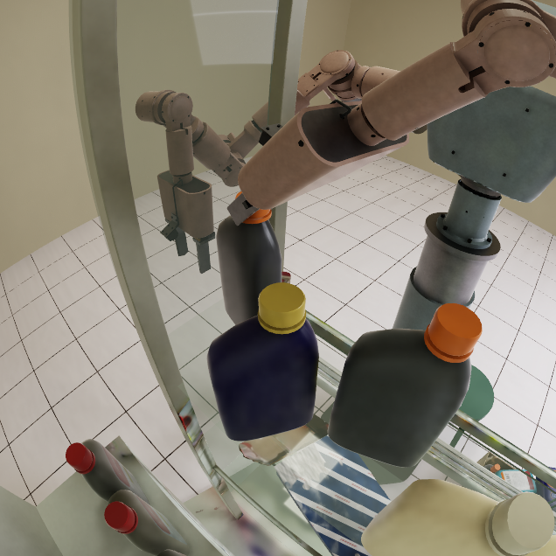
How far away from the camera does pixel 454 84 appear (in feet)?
0.614

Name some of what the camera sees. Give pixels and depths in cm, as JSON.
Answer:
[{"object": "cream bottle", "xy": [455, 546], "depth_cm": 16.8}, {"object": "dark blue bottle", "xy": [265, 385], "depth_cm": 34.3}, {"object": "dark grey bottle", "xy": [399, 415], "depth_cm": 30.9}]

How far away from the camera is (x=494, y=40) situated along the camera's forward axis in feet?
0.507

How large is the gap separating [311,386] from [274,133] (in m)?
0.276

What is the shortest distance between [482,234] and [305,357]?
0.542 metres

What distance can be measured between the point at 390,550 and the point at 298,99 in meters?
0.819

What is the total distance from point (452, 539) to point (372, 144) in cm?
31.5

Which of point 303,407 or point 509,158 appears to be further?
point 509,158

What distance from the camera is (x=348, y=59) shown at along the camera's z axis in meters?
0.677

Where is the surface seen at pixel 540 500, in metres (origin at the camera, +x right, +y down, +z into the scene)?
(0.168, 0.142, 0.145)

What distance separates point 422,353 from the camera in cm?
27.0

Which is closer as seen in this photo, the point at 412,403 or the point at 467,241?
the point at 412,403

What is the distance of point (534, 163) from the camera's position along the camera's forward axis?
459mm

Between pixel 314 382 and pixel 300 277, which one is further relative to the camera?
pixel 300 277

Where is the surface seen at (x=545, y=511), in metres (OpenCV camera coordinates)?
(0.168, 0.147, 0.138)

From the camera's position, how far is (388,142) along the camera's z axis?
291 mm

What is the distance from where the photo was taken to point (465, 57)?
0.176m

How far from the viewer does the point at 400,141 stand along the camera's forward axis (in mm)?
305
